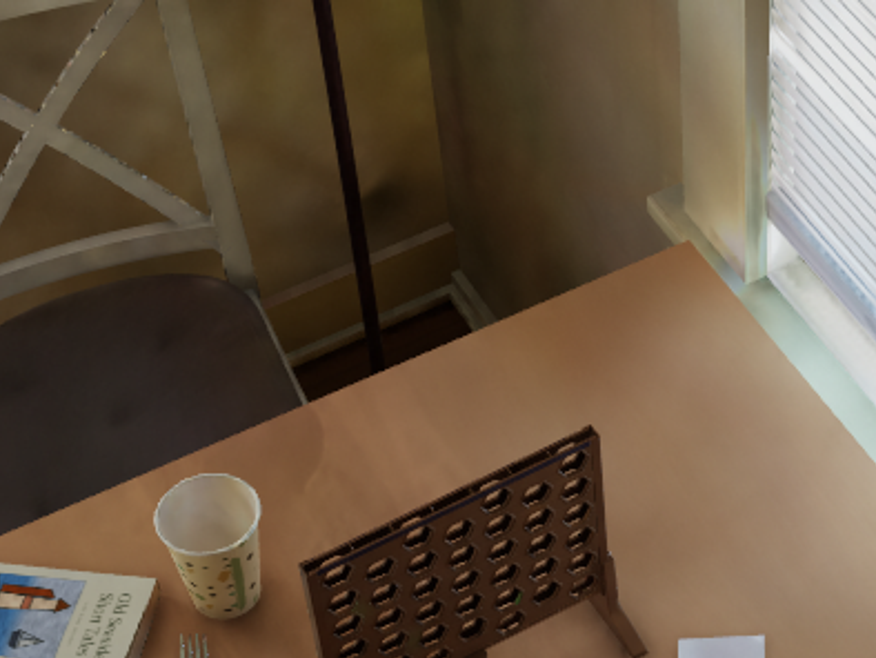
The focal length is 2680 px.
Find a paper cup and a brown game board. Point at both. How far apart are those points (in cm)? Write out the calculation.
Paper cup: at (198, 507), depth ~ 229.8 cm
Brown game board: at (327, 650), depth ~ 210.2 cm
Difference across the image ~ 16.5 cm
Depth difference = 229.8 - 210.2 = 19.6 cm
Straight-line distance = sqrt(difference across the image**2 + depth difference**2) = sqrt(16.5**2 + 19.6**2) = 25.6 cm
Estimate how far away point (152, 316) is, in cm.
290.1
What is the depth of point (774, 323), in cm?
254.4
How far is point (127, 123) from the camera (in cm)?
312.6
